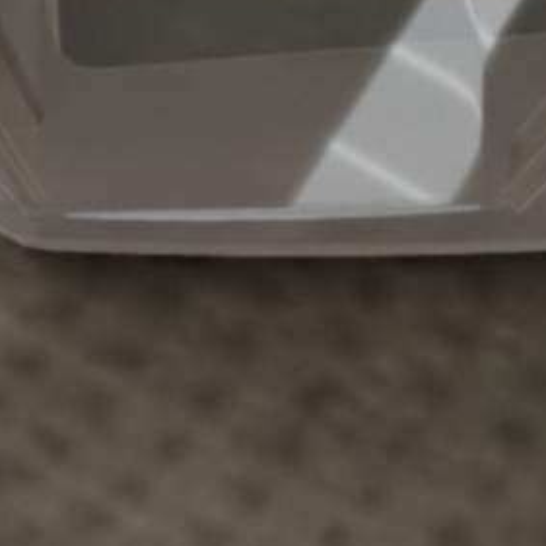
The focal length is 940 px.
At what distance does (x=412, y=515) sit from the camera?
0.390 feet

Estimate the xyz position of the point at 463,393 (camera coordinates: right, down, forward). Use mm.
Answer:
(25, 16, 123)

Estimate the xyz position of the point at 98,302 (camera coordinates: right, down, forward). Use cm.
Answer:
(-2.3, 0.4, 12.5)

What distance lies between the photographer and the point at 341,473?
12.0 cm

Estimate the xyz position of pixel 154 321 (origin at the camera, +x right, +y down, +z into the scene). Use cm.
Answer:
(-1.6, 0.7, 12.5)

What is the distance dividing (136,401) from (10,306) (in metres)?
0.021

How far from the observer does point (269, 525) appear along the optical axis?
4.65 inches

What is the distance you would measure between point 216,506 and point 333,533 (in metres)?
0.015

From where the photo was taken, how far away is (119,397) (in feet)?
0.400

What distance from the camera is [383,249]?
4.82 inches

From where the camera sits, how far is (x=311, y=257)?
12.8 centimetres

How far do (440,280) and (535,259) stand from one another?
0.044 feet

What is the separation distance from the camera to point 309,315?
0.413ft

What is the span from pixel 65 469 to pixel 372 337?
1.73 inches

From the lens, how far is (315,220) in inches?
4.71

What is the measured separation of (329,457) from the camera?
0.396ft
